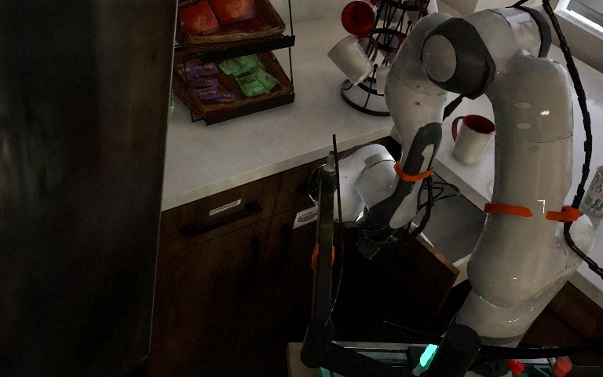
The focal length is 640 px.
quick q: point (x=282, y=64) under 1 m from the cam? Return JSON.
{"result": false}

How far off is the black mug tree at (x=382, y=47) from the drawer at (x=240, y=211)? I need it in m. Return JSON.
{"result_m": 0.59}

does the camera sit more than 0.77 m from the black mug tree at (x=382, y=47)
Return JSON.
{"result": true}

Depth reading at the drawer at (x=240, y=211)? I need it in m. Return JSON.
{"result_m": 1.61}

